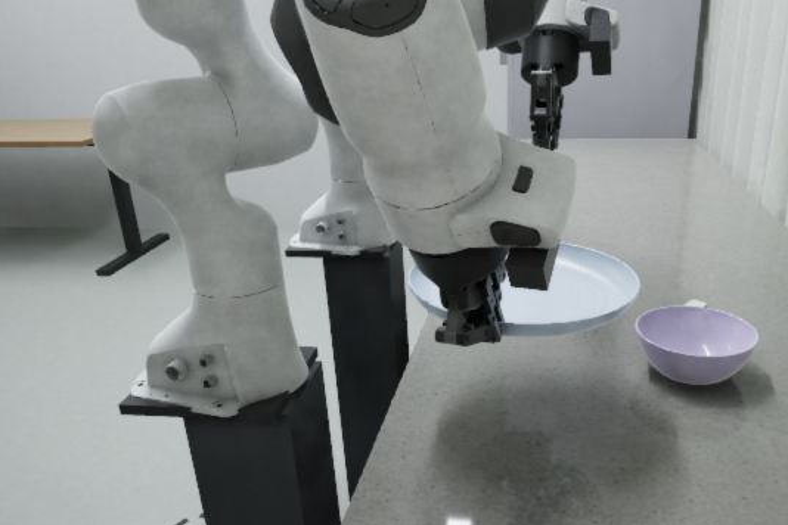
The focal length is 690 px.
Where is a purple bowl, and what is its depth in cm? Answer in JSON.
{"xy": [714, 347], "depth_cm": 83.8}
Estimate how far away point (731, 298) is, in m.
1.018
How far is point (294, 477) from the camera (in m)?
0.888
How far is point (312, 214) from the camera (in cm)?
140.7
